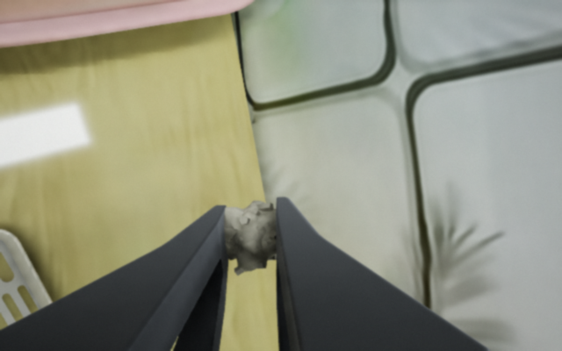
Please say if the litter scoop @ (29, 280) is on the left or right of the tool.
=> left
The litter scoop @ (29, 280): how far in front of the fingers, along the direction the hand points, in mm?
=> about 170 mm
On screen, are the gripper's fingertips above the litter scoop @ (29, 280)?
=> yes
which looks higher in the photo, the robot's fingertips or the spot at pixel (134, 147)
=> the spot at pixel (134, 147)
